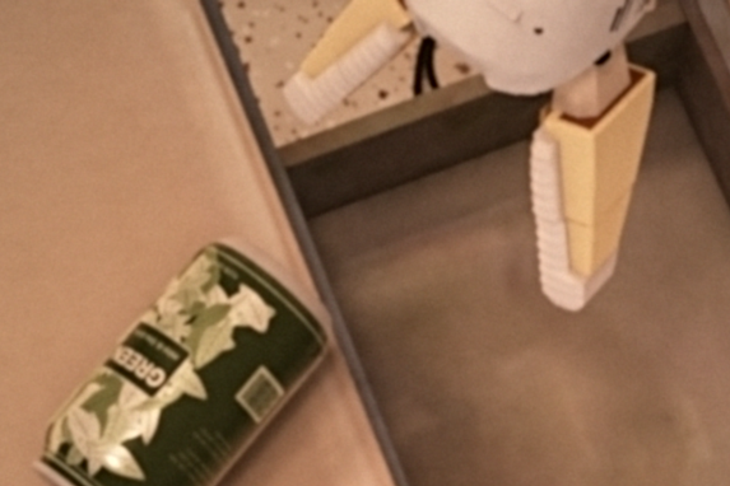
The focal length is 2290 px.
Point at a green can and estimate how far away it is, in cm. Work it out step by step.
Pixel: (156, 391)
Endpoints: (121, 337), (247, 446)
Size in pixels = √((247 - 121)² + (446 - 337)²) = 167 px
Physical size ≈ 6.5 cm
Distance from the camera = focal length · physical size / size in pixels = 2290 · 6.5 / 167 = 89.1 cm
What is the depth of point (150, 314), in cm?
90.0
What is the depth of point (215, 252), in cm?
90.1
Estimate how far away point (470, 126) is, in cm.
140.2
